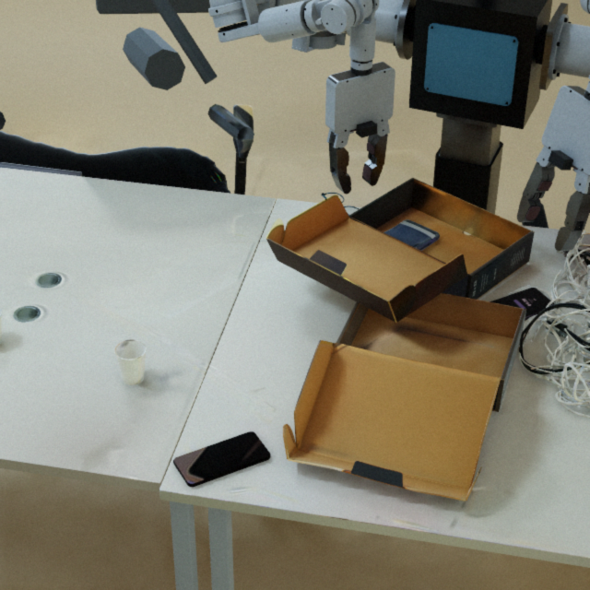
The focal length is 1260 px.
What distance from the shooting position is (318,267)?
251.6 cm

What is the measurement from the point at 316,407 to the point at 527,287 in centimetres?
63.1

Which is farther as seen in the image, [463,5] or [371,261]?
[463,5]

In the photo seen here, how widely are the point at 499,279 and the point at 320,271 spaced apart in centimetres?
43.5

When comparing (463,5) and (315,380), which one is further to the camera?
(463,5)

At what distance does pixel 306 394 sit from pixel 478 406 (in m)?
0.32

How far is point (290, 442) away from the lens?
2265mm

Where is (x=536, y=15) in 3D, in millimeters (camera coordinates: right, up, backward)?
(538, 624, -2799)

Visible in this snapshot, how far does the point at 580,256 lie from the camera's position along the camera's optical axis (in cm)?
278.2

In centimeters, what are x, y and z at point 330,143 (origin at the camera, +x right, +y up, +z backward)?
(7.9, 33.8, -279.9)

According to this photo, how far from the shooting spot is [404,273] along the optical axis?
2.61 metres

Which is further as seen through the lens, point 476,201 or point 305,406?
point 476,201

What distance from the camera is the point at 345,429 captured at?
2.31 m

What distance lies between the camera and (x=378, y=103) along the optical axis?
276.3 centimetres

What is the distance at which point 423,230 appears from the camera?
9.363 feet

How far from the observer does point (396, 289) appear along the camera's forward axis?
8.411 feet

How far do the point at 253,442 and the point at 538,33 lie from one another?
120.8 cm
